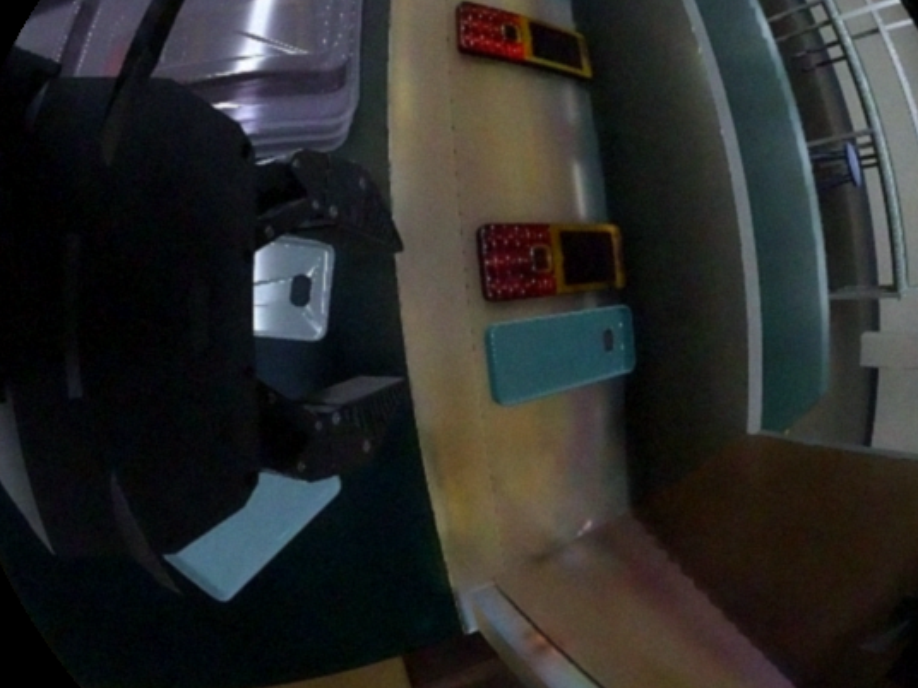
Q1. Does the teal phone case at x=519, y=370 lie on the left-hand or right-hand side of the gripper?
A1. right

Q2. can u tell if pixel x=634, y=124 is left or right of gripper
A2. right

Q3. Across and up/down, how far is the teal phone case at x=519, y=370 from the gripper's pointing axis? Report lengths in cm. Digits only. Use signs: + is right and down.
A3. [6.5, 4.1]

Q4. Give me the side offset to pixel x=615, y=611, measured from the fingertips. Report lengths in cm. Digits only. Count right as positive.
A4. 13.8

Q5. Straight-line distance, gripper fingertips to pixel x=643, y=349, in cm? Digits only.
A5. 25.1

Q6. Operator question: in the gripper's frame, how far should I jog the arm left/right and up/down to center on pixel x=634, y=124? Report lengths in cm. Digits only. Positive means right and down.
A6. [17.7, -19.8]

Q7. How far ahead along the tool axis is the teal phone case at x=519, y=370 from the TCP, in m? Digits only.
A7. 0.095

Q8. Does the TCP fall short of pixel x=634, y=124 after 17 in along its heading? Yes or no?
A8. no

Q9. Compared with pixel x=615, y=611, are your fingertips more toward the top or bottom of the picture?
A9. top

